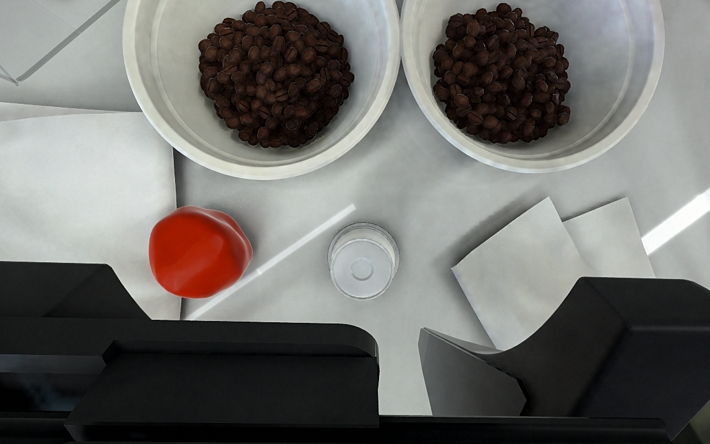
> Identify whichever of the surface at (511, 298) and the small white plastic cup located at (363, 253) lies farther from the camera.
the surface at (511, 298)
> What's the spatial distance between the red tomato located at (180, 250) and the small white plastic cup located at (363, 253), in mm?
about 102 mm
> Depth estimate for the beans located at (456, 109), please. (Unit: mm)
about 217 mm
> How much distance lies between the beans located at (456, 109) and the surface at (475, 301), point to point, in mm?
about 130 mm
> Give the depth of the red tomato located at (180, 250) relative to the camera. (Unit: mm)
about 192 mm
